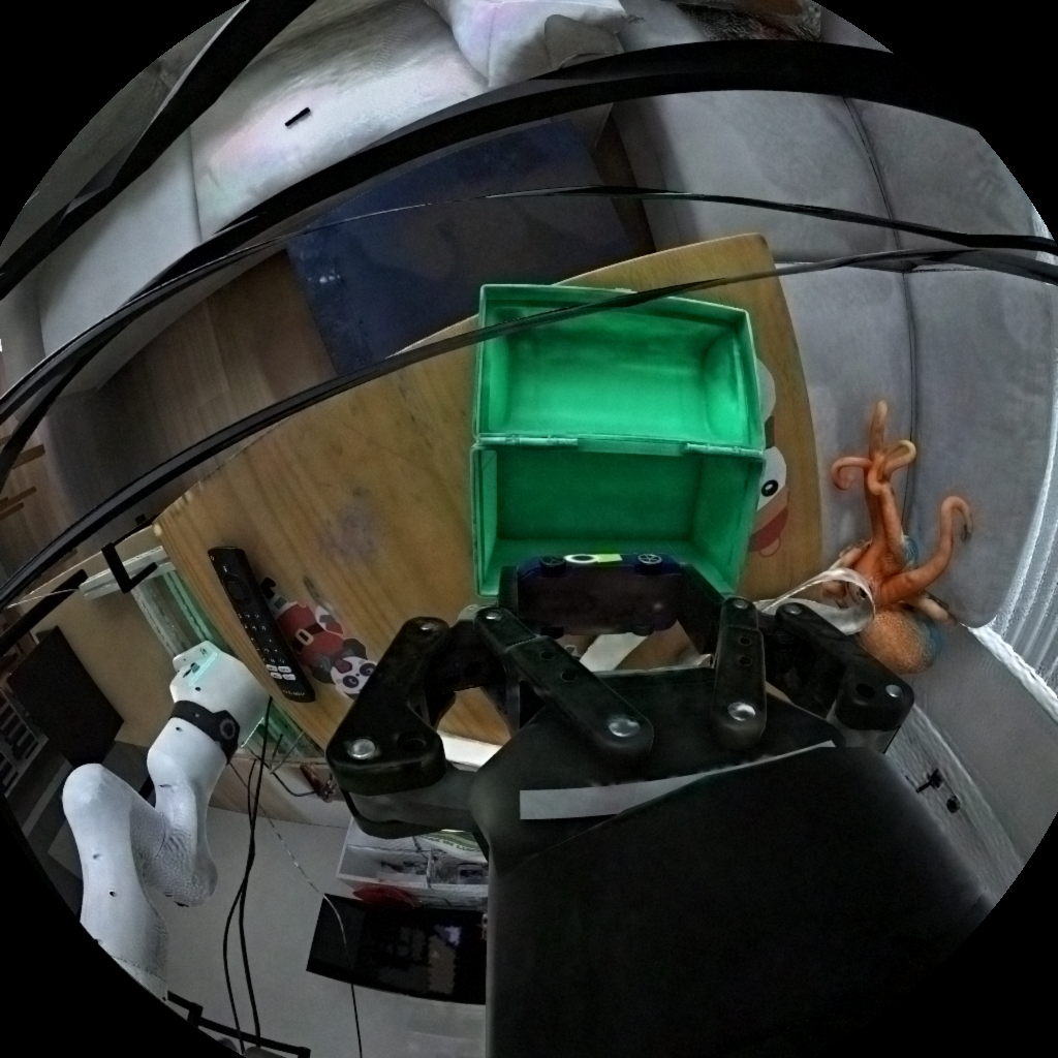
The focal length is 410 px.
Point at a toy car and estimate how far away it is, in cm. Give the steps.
Position in the image: (542, 591)
Endpoints: (598, 553), (601, 634)
Size in the image = sqrt((601 - 598)^2 + (634 - 553)^2) = 81 px
Real size: about 3.3 cm
Depth = focal length * real size / size in the image = 410 * 3.3 / 81 = 16.7 cm
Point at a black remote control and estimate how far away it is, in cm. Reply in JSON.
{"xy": [263, 630], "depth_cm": 26.6}
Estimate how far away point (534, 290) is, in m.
0.17
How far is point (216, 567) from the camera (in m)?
0.25
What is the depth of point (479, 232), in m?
0.59
